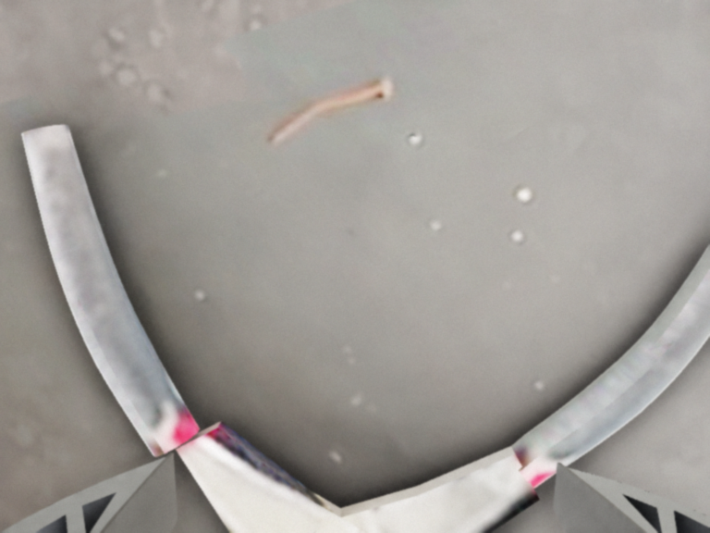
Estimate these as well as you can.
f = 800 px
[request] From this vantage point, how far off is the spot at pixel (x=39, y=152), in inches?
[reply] 6.7
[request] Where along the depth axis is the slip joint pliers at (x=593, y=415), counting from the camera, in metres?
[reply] 0.174
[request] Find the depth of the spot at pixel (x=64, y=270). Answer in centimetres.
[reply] 17.2
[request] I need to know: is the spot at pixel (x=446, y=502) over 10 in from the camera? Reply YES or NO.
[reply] NO
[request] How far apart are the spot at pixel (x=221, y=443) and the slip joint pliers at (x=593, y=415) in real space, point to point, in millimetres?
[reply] 82
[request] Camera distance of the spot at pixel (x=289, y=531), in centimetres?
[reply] 18.0
